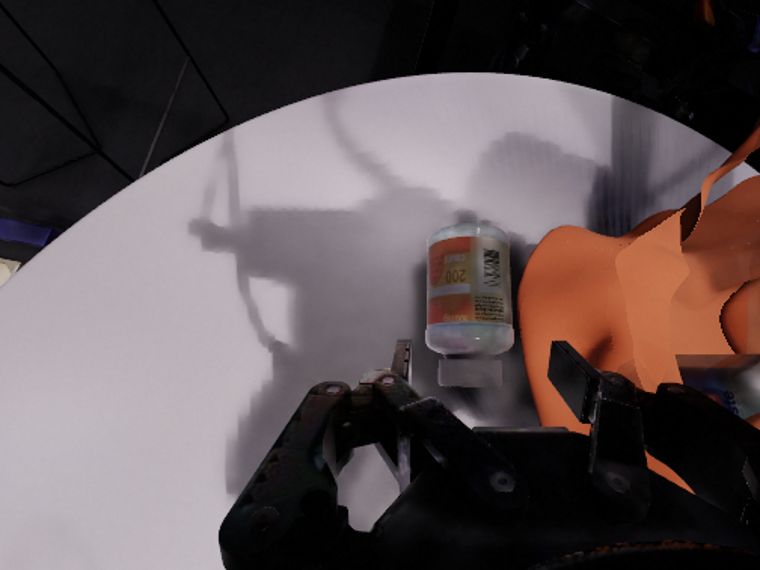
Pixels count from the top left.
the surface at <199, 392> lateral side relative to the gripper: left
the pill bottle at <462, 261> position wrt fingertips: left: 0.5cm, then up: 4.2cm, then forward: 3.2cm
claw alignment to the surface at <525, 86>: right: 6.9cm, then up: 18.0cm
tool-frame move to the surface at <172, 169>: left: 19.2cm, then up: 9.7cm, then forward: 7.4cm
